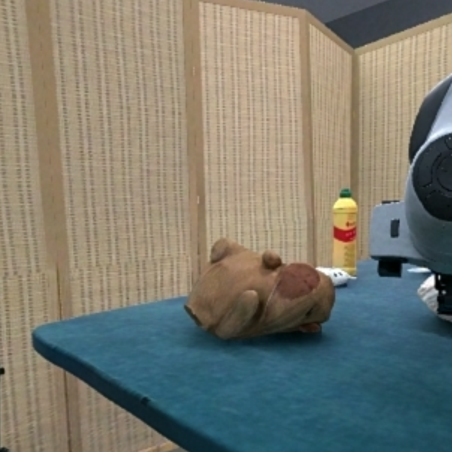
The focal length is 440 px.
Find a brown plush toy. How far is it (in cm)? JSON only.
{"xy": [231, 291], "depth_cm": 63.7}
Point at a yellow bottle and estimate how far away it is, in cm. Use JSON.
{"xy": [343, 231], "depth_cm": 115.3}
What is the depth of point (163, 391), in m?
0.478
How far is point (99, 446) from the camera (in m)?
1.499
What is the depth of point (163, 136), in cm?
152.6
